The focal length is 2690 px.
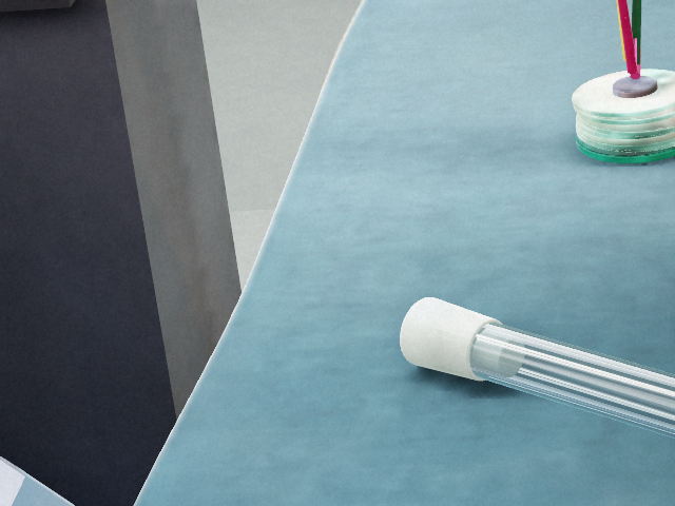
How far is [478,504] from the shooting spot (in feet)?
2.114

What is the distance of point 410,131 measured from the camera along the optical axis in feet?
2.833

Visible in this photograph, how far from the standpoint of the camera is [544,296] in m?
0.742

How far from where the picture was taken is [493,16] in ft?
3.120

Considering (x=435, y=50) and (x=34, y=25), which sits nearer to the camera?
(x=435, y=50)

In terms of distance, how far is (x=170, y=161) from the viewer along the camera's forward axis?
3.687ft

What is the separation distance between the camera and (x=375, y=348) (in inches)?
28.59

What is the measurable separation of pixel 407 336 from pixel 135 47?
1.316ft

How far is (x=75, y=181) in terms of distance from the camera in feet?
3.521

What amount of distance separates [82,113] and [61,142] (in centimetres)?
1.6

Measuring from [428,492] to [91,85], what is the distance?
0.437 m

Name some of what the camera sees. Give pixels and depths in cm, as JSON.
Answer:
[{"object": "feather toy", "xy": [619, 124], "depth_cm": 81.3}, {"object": "clear test tube", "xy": [495, 347], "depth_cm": 68.6}]

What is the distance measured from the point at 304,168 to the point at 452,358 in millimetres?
166

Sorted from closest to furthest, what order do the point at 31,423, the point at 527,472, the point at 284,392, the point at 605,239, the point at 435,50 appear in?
the point at 527,472 < the point at 284,392 < the point at 605,239 < the point at 435,50 < the point at 31,423

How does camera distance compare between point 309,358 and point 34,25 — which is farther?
point 34,25

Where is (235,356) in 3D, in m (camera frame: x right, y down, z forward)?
(-0.028, 0.028, 0.732)

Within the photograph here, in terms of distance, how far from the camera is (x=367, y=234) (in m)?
0.795

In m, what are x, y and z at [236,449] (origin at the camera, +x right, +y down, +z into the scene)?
(-0.026, 0.050, 0.684)
